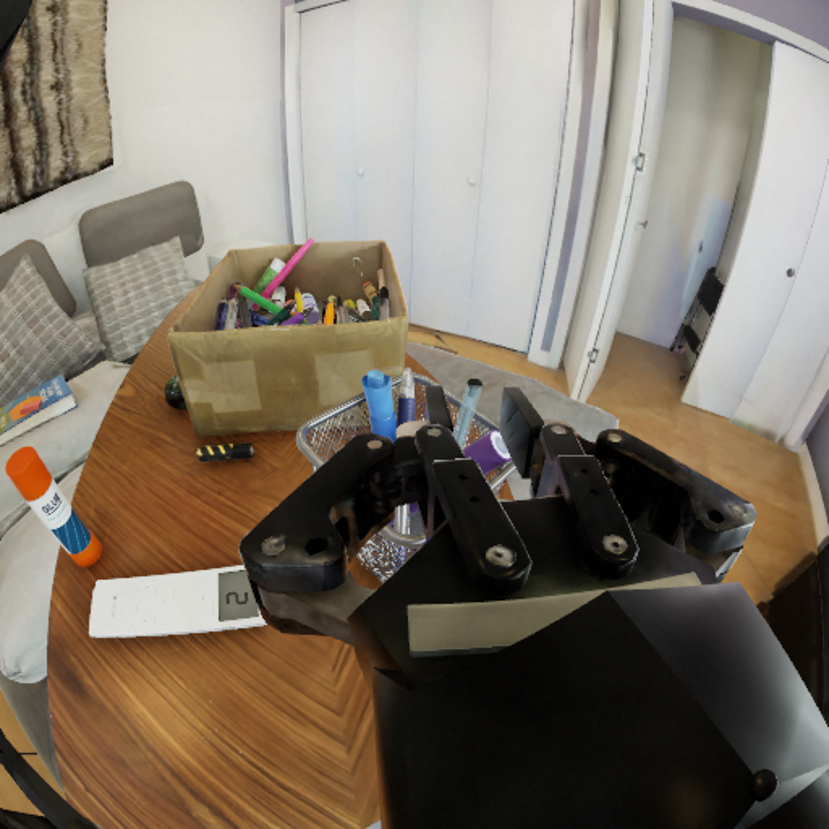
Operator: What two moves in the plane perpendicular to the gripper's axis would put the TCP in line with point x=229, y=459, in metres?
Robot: left 0.176 metres / down 0.107 metres
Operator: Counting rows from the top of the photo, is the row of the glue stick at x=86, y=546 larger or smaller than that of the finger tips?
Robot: larger
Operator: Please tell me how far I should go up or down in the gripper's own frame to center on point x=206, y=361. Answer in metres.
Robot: down 0.024 metres
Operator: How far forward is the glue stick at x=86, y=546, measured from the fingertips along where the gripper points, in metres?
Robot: 0.020 metres
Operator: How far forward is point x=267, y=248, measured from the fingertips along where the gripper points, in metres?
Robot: 0.369 metres
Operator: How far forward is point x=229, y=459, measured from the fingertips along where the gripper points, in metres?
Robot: 0.132 metres
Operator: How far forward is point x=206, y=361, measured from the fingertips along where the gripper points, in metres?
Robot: 0.146 metres
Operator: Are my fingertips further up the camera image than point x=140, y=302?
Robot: no
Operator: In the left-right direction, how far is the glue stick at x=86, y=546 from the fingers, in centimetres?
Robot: left 26.6 centimetres
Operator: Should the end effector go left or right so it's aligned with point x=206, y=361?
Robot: left
